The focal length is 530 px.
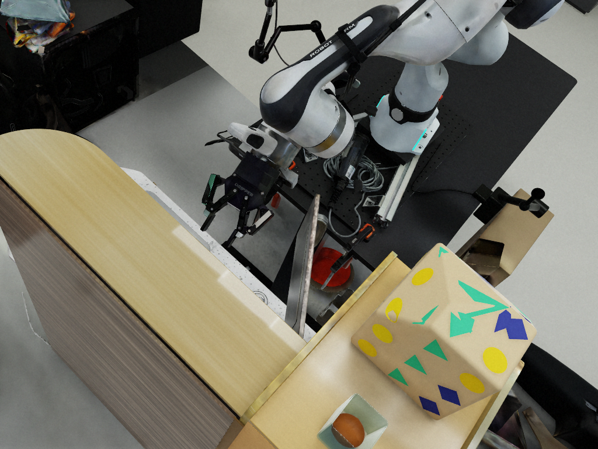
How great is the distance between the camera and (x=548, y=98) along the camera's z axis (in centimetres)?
183.1

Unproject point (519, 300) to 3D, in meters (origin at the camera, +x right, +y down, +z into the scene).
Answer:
(0.924, 0.319, 2.236)

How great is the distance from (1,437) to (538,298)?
2.030 metres

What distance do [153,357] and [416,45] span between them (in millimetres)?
639

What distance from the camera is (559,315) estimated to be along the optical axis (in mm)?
2246

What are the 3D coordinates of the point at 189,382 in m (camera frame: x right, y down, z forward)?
(-0.166, 0.239, 0.808)

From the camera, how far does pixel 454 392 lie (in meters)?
0.722

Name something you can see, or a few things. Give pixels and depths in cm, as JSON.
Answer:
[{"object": "grey cable", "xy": [370, 165], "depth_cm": 141.1}, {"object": "microwave door", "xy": [296, 315], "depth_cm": 91.3}]

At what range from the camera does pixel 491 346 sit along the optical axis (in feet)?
2.254

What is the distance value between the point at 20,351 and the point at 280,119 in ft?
4.279

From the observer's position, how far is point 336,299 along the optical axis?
1.127m

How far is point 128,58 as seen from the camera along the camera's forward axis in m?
2.174

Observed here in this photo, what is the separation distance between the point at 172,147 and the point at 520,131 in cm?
133.6

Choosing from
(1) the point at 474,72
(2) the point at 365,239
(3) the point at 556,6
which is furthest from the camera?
(1) the point at 474,72

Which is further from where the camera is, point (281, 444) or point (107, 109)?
point (107, 109)

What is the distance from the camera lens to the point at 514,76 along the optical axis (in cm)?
185.0

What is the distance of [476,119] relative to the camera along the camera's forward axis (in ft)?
5.506

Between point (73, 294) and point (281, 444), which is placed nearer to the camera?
point (281, 444)
